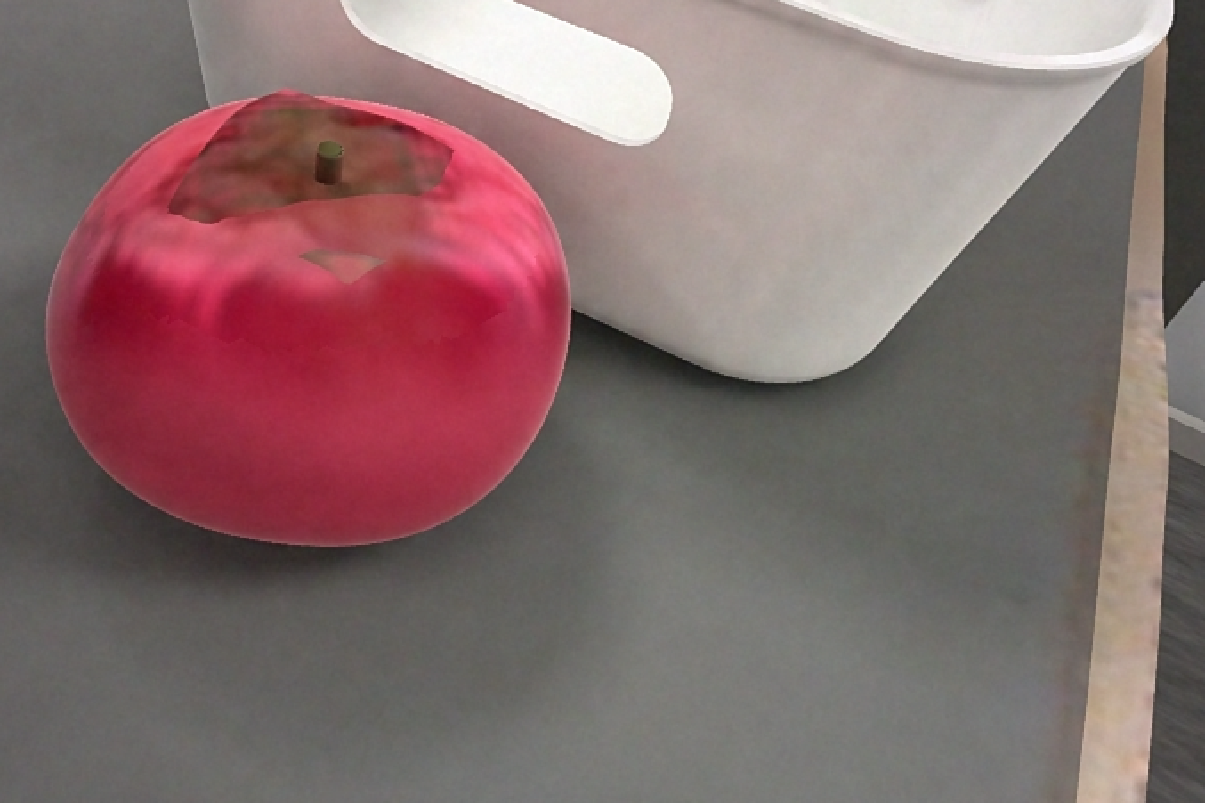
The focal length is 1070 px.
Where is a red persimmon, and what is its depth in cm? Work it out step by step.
Location: (371, 241)
Edges: (53, 277), (563, 363)
Span in pixels = √((563 − 53)² + (363 − 277)²) = 517 px
Real span ≈ 7.7 cm
Distance = focal length × real span ÷ span in pixels = 1070 × 7.7 ÷ 517 = 15.9 cm
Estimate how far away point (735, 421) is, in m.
0.226
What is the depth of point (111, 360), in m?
0.148
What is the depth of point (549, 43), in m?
0.319
